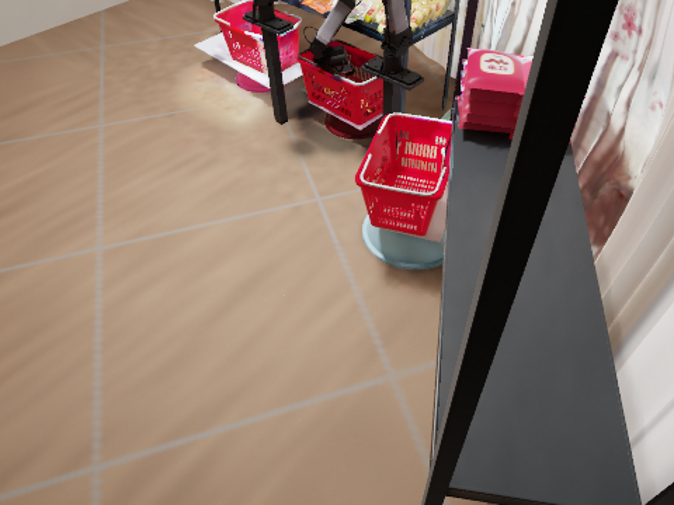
In the comparison between the white board at (218, 42) and the red basket at (391, 197), the closer to the camera is the red basket.
From where the picture was taken, the spot at (243, 89) is about 2.55 meters away.
The camera sees the spot at (455, 150) at a depth of 1.43 meters.
The spot at (219, 54) lies at roughly 2.54 meters from the camera.
Between the spot at (497, 169) and the spot at (228, 51), the one closer to the camera is the spot at (497, 169).
The range from the camera to the spot at (492, 68) is 1.37 meters.
The camera sees the spot at (560, 351) at a depth of 0.99 meters.
From the spot at (497, 169) to the red basket at (391, 197) it is 0.31 meters.
